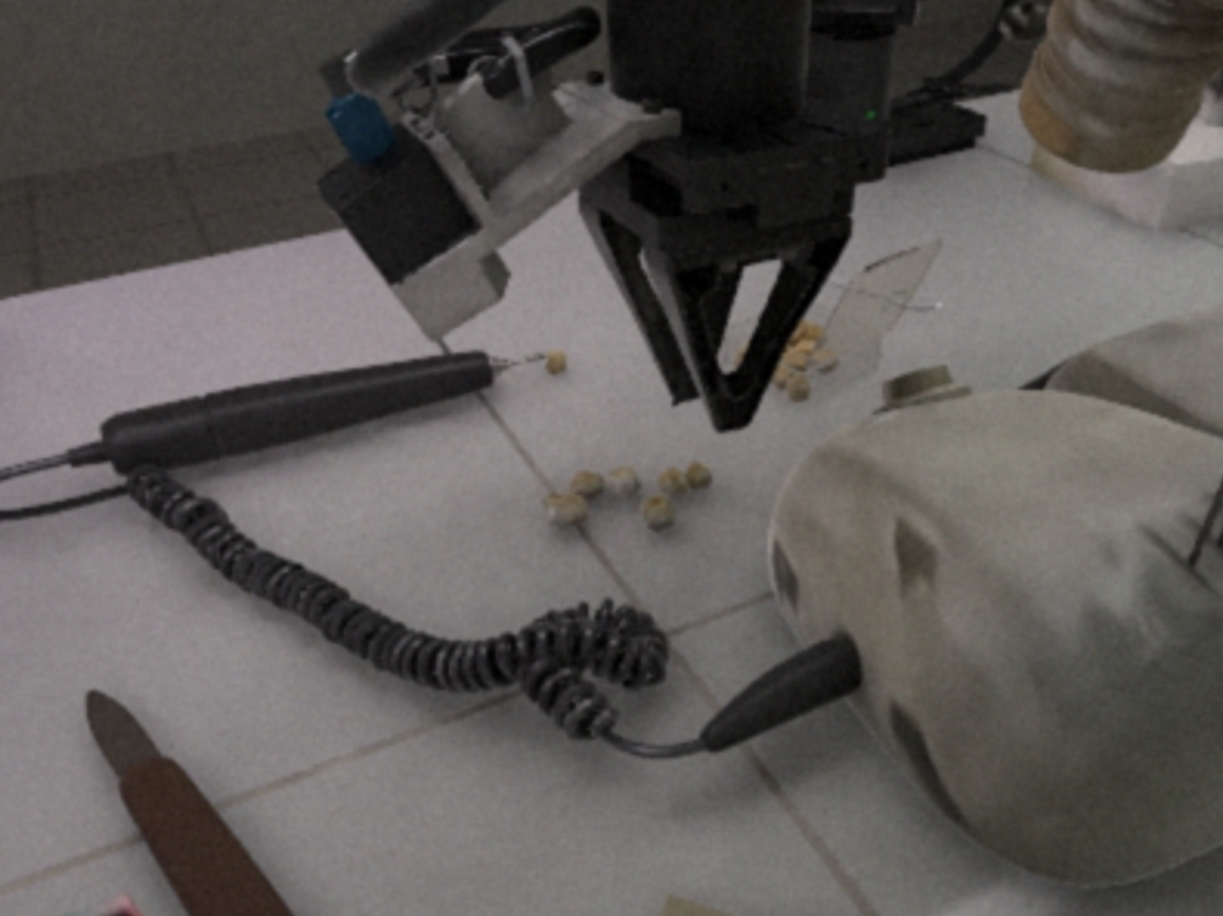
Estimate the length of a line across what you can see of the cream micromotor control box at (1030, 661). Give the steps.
True size: about 12.9 cm
Endpoints: (1015, 866), (1051, 390)
Size in the image = sqrt((1051 - 1015)^2 + (866 - 390)^2) = 477 px
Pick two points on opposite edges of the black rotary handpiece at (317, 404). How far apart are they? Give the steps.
True size: about 19.1 cm
Endpoints: (68, 458), (544, 357)
Size in the image = sqrt((544 - 68)^2 + (458 - 357)^2) = 487 px
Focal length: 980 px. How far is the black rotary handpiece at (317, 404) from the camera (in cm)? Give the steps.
Depth = focal length * true size / size in the image = 980 * 19.1 / 487 = 38.4 cm
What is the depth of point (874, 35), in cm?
58.2
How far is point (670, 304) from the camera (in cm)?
29.6
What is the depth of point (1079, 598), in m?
0.212
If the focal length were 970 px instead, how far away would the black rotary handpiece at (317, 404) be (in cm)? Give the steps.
Depth = focal length * true size / size in the image = 970 * 19.1 / 487 = 38.0 cm
